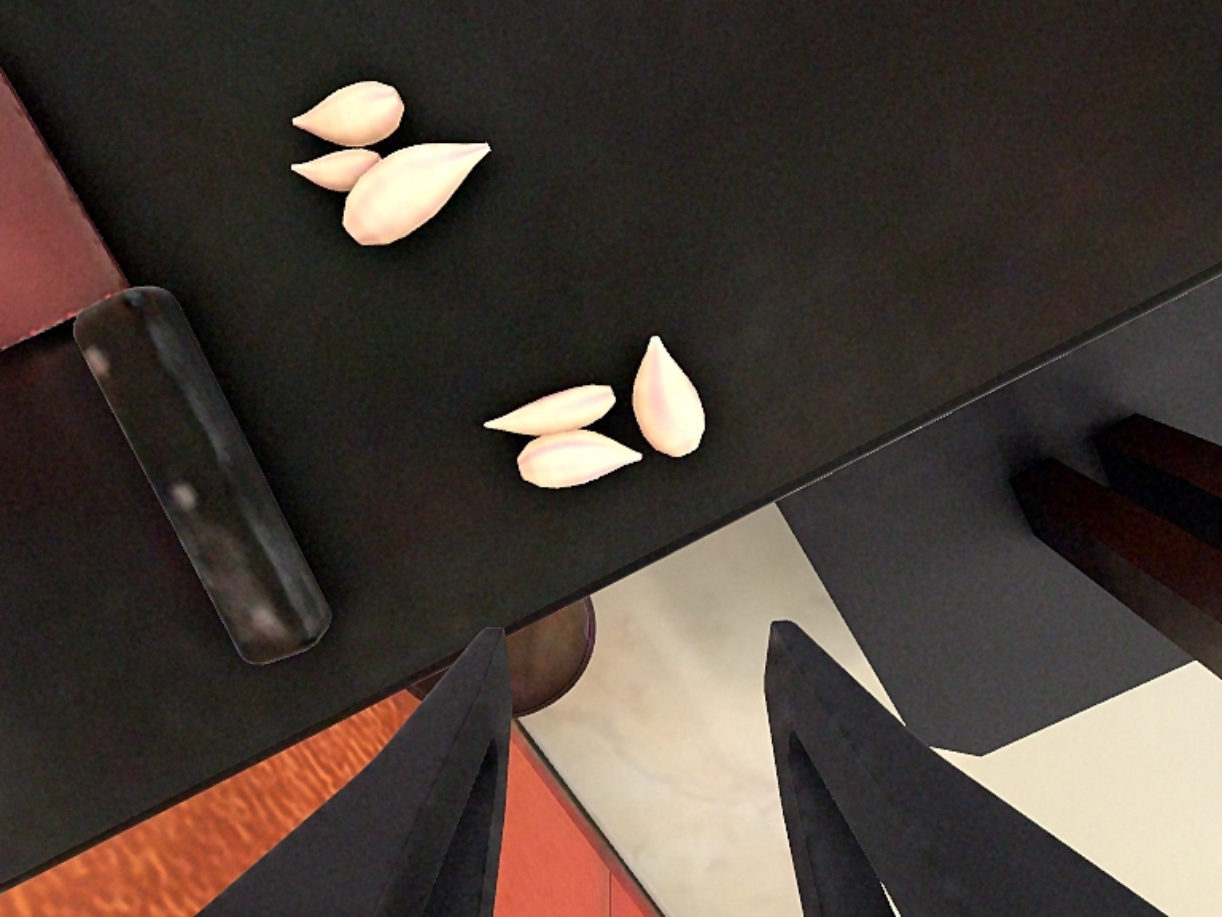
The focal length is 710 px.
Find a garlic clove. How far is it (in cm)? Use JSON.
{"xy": [657, 414], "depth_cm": 19.5}
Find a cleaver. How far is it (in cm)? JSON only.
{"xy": [40, 285], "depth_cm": 19.1}
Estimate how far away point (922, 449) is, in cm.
77.3
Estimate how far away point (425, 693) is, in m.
0.830
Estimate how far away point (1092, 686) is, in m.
0.874
